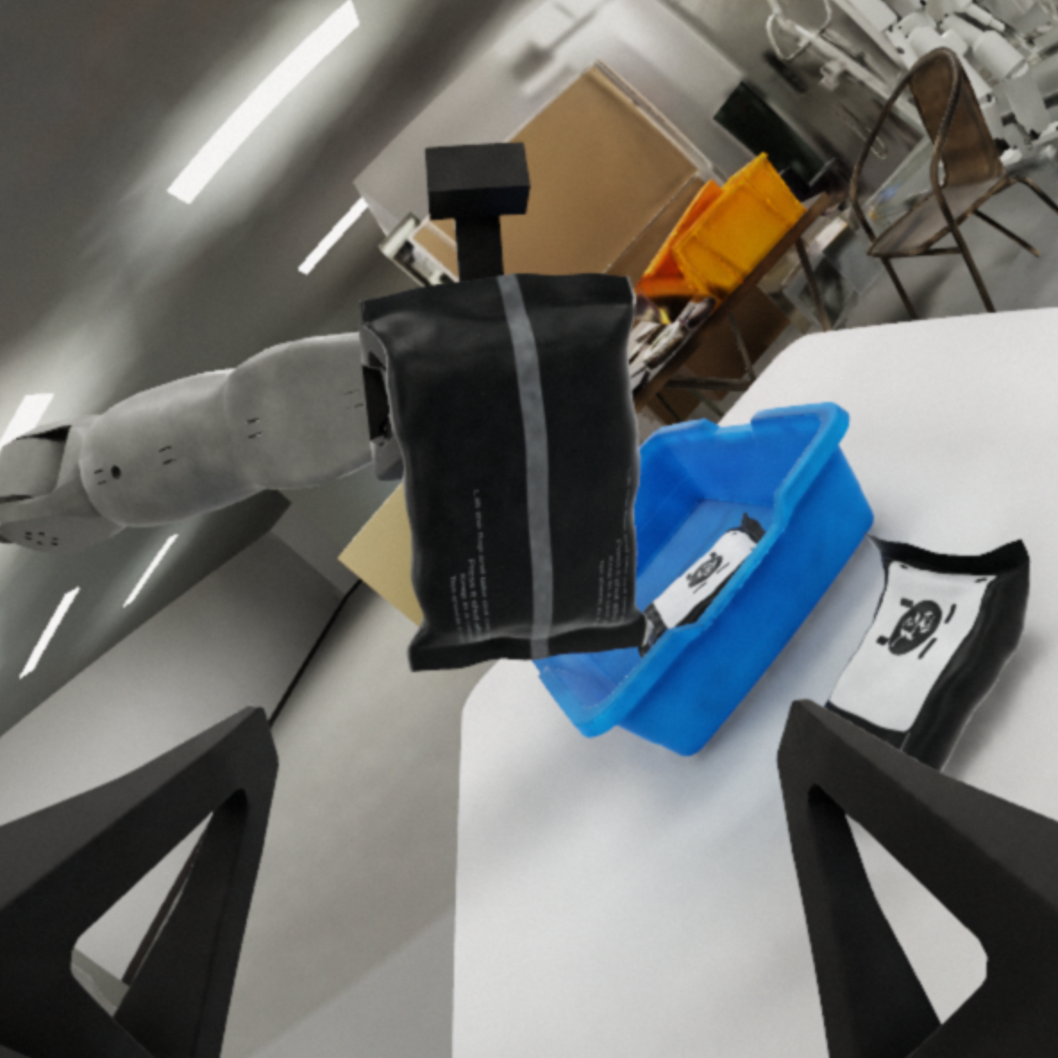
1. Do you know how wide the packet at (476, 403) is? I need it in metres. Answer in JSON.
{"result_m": 0.07}
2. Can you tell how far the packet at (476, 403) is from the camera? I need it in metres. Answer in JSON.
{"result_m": 0.19}
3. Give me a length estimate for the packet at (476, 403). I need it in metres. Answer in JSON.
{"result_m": 0.13}
